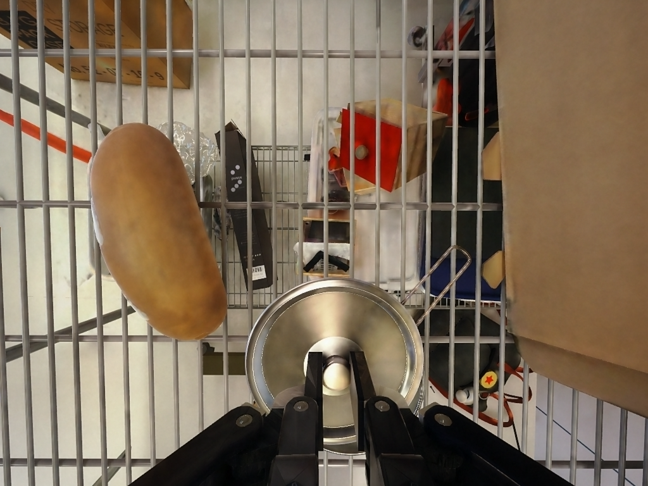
**Question:** Could you work out the distance between the toy bread at (140,223) and the round metal container at (413,291), in cm?
**Answer:** 16.4 cm

**Question:** nearer the camera? the round metal container at (413,291) or the toy bread at (140,223)
**Answer:** the toy bread

**Question:** Please tell me the depth of the point at (403,49) as seen from the camera. Measure in cm.
**Answer:** 18.0 cm

**Question:** Calculate the distance from the point at (86,80) to the point at (414,450). Measure in cm.
**Answer:** 138.2 cm

**Question:** Need depth of the point at (86,80) from the camera. Measure in cm.
**Answer:** 87.3 cm

**Question:** Verify: the point at (238,195) has smaller depth from the camera than the point at (562,393). Write 1 for yes and 0 for no.
**Answer:** 1

